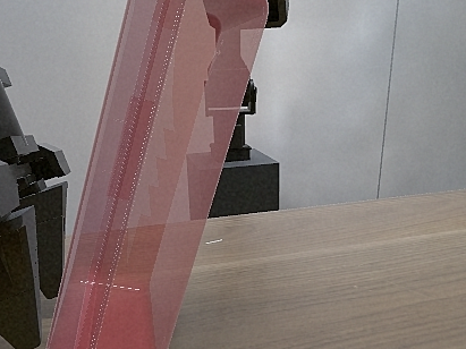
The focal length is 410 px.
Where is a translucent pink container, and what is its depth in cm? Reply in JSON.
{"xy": [130, 309], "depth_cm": 18.7}
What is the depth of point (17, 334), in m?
0.203
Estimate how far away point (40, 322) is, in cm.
20.8
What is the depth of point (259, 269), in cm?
33.2
